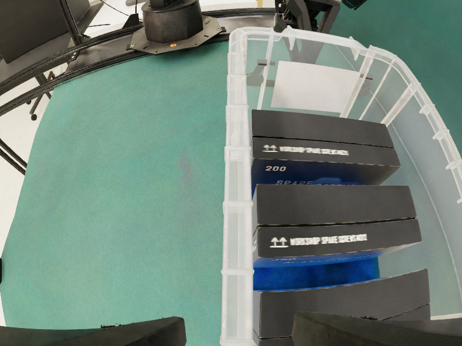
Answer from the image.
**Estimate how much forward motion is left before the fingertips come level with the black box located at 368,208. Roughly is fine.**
9 cm.

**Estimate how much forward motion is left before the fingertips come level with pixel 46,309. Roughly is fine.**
14 cm.

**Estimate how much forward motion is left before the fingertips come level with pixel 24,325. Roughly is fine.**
12 cm.

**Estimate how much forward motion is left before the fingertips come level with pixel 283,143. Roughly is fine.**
11 cm.

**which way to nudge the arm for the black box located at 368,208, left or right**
Right.

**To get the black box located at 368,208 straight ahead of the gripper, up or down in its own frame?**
Up.

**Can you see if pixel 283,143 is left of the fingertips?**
No.

